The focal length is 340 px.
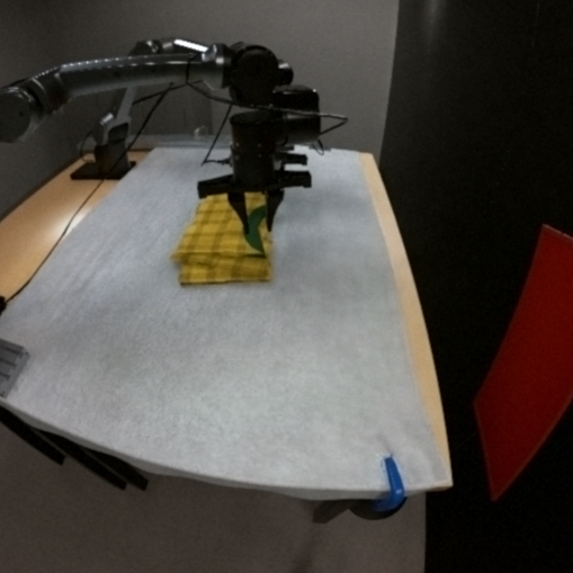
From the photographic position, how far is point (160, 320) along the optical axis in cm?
44.6

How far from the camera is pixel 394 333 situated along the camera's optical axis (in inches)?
17.54

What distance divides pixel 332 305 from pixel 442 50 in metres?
1.265

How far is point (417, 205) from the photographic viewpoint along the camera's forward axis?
1.474 metres

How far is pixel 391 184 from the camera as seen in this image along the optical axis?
206.0 cm

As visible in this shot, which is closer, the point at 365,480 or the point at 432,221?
the point at 365,480

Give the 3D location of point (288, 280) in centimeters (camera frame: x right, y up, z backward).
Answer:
(0.3, 0.9, -51.5)

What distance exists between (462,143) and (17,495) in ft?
6.511

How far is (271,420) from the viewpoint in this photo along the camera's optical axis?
0.352m

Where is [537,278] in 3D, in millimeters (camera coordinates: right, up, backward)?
(464, 4, -500)

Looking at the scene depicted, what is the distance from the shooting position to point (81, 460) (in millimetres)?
657

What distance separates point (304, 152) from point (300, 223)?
376 millimetres

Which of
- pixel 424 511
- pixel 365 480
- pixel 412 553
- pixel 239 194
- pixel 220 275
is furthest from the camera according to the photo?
pixel 424 511

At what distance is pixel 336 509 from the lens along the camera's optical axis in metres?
0.632

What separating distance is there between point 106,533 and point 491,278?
135.3 cm

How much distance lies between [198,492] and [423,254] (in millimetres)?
1240

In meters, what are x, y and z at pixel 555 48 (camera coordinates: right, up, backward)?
(0.561, 0.462, -0.400)

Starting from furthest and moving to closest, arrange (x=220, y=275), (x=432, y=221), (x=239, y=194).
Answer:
(x=432, y=221) → (x=220, y=275) → (x=239, y=194)

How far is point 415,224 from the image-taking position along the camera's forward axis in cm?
148.0

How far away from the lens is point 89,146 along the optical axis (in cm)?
94.4

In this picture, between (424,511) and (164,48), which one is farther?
(424,511)

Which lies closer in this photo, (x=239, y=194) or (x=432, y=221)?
(x=239, y=194)

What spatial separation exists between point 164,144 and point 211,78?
2.327ft
